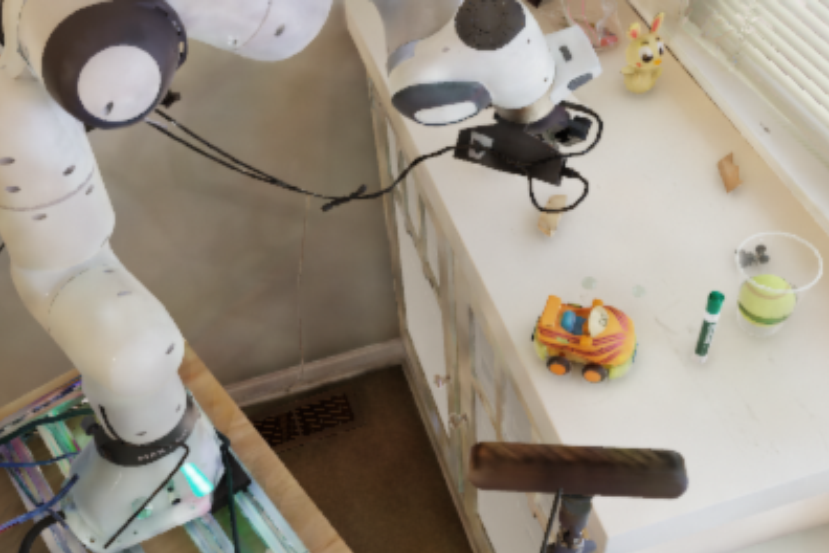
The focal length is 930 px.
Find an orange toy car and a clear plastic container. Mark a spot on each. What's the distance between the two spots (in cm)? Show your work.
Orange toy car: pixel (576, 340), depth ≈ 111.7 cm
Clear plastic container: pixel (763, 304), depth ≈ 109.3 cm
Offset in the image plane ≈ 21.7 cm
Depth offset = 111.7 − 109.3 = 2.4 cm
Straight-line distance = √(offset in the image plane² + depth offset²) = √(21.7² + 2.4²) = 21.8 cm
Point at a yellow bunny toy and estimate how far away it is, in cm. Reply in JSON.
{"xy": [635, 80], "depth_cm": 143.3}
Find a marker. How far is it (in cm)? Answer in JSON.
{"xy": [708, 329], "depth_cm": 108.5}
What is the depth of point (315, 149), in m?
1.971
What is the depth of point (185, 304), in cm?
220.4
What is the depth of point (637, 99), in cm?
146.2
